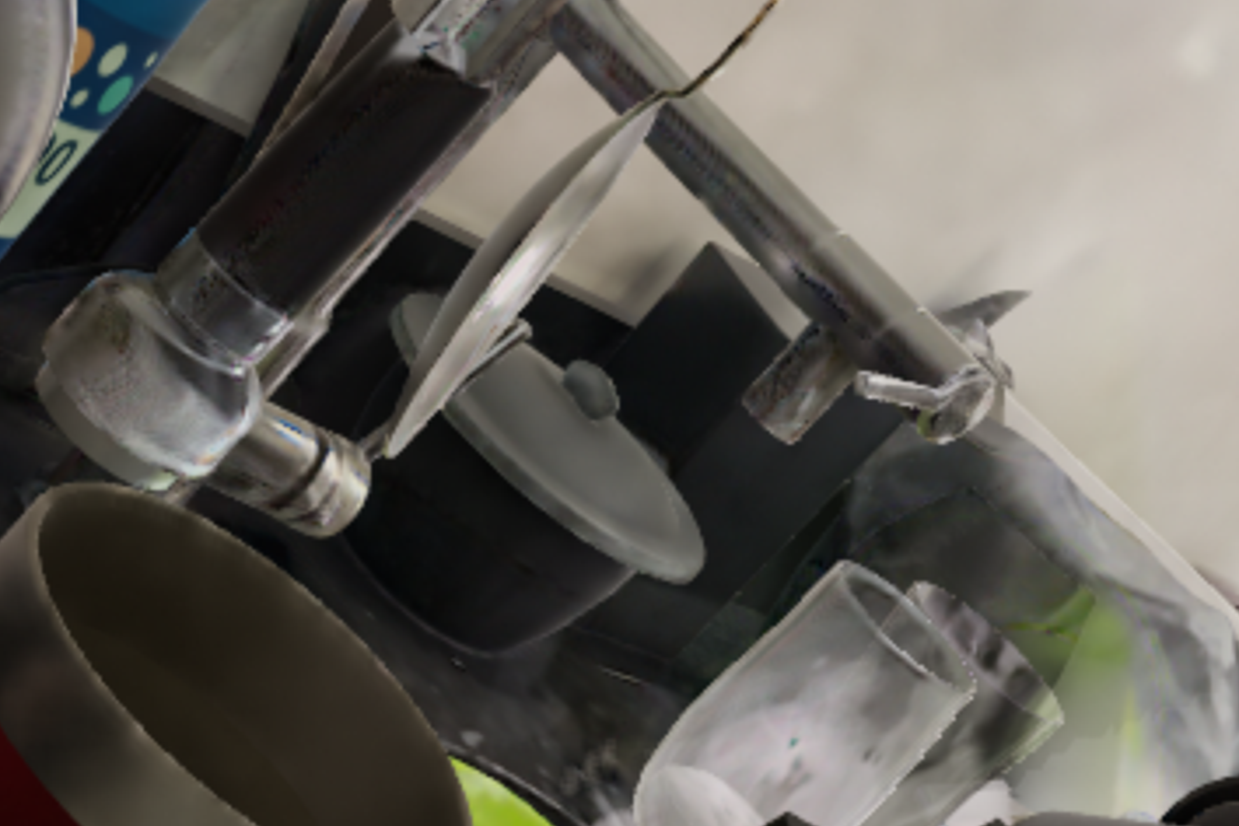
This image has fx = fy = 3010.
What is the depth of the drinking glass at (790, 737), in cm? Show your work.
Physical size ≈ 7.0 cm
Edges: (725, 672), (867, 814)
Size in the image = sqrt((867 - 725)^2 + (814 - 672)^2) = 201 px
Distance = focal length * physical size / size in the image = 3010 * 7.0 / 201 = 104.8 cm
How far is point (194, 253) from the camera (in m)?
0.68
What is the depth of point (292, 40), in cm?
102.3
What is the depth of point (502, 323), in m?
0.52
